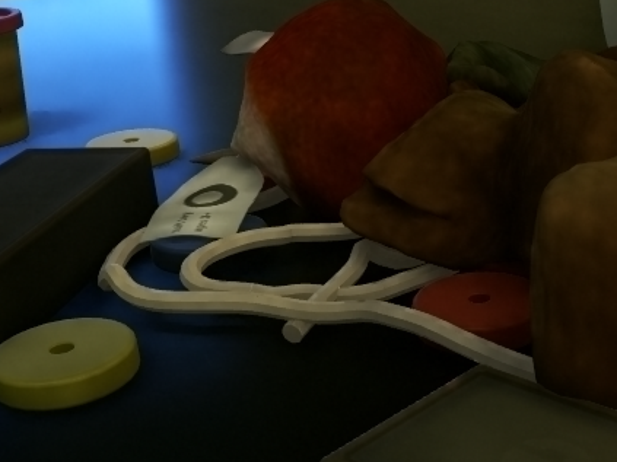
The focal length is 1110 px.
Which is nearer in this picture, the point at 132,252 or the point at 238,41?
the point at 132,252

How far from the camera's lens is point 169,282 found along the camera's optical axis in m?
0.369

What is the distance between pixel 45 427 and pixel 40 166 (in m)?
0.142

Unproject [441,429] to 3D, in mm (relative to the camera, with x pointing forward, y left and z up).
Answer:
(210, -25, -38)

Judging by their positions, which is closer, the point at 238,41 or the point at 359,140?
the point at 359,140

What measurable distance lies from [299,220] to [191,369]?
115 mm

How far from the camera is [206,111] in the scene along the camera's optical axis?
22.77 inches

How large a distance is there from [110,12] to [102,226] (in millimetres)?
553

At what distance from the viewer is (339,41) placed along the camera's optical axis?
38.2 cm

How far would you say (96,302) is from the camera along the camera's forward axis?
359mm

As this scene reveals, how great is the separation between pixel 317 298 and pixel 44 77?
410 mm

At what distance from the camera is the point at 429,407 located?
0.716 ft

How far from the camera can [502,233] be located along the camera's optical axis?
33.2cm

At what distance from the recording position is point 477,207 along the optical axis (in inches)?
13.26

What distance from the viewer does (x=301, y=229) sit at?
372mm

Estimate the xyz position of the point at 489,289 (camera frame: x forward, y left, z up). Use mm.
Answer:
(315, -51, -17)

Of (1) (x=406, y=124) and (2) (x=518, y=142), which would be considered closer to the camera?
(2) (x=518, y=142)
